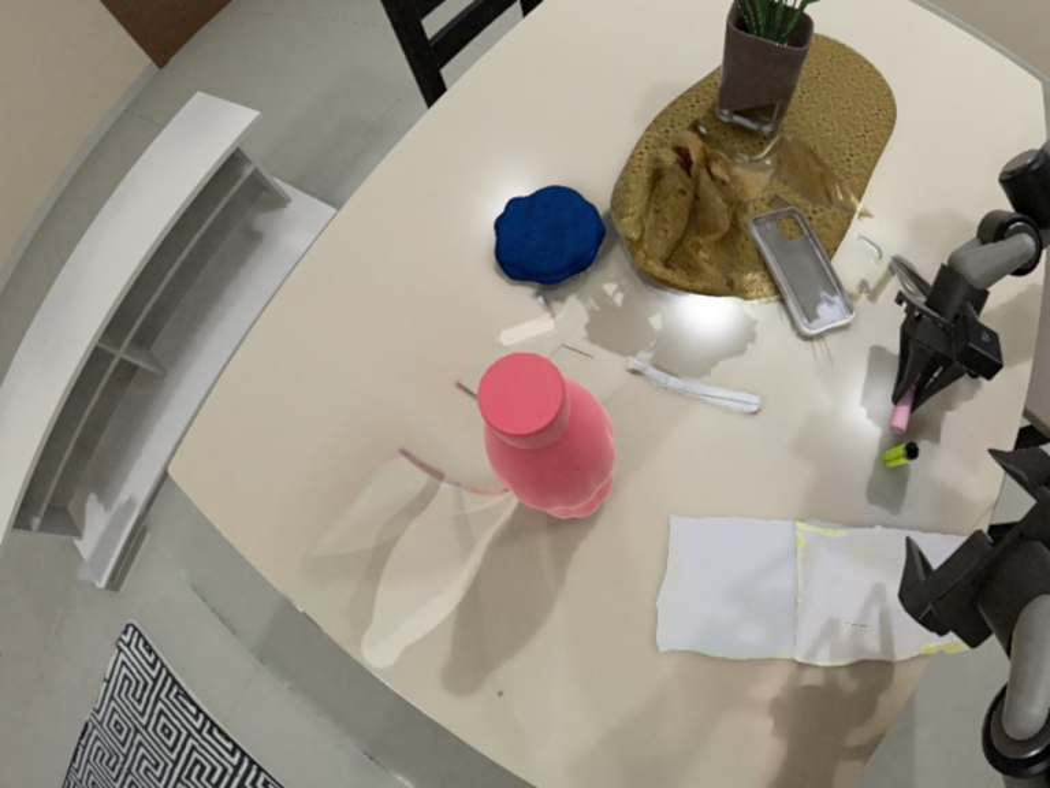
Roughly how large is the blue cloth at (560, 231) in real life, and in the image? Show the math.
Actual size ≈ 12.2 cm
Opposite edges: (493, 253), (601, 219)
Size in the image = √((601 - 493)² + (253 - 219)²) = 113 px
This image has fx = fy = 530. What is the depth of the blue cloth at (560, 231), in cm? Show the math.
Depth = focal length · actual size / size in the image = 530 · 12.2 / 113 = 57.2 cm
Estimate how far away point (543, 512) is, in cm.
48.6
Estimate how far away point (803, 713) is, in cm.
39.1
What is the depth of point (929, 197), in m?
0.507
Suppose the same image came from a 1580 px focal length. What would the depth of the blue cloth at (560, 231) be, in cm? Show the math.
Depth = focal length · actual size / size in the image = 1580 · 12.2 / 113 = 170.6 cm
